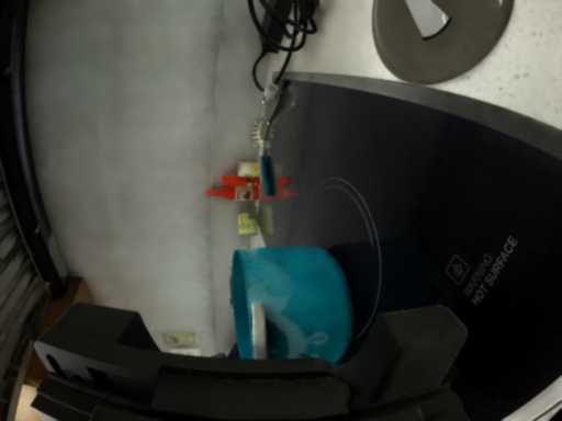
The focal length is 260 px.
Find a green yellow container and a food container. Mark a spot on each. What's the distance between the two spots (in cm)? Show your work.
Green yellow container: pixel (244, 228), depth ≈ 54.0 cm
Food container: pixel (246, 171), depth ≈ 50.3 cm
Gap in the image plane ≈ 11.4 cm
Depth gap = 54.0 - 50.3 = 3.7 cm
Total distance = √(gap in the image plane² + depth gap²) = √(11.4² + 3.7²) = 12.0 cm
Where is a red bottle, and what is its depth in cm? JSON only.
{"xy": [244, 182], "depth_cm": 52.4}
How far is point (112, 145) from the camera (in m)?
0.456
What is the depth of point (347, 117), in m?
0.191
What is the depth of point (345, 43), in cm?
19.1
